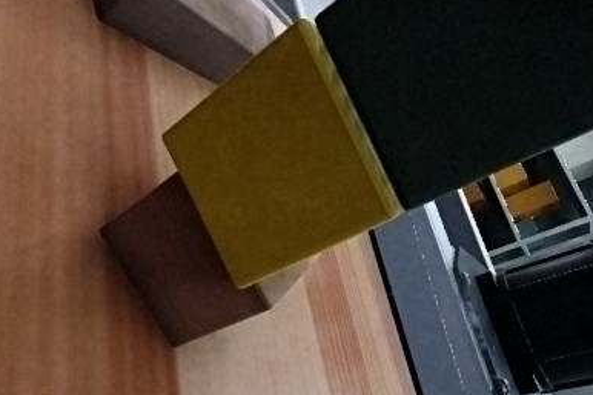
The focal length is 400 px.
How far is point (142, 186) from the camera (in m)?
0.096
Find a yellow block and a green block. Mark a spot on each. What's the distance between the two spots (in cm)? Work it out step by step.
Yellow block: at (291, 189), depth ≈ 5.6 cm
Green block: at (487, 59), depth ≈ 4.4 cm
Gap in the image plane ≈ 2.4 cm
Depth gap = 5.6 − 4.4 = 1.2 cm
Straight-line distance = √(gap in the image plane² + depth gap²) = √(2.4² + 1.2²) = 2.7 cm
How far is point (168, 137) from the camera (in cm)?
6.3
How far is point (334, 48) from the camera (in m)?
0.051
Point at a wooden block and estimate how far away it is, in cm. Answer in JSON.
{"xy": [149, 2], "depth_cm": 10.5}
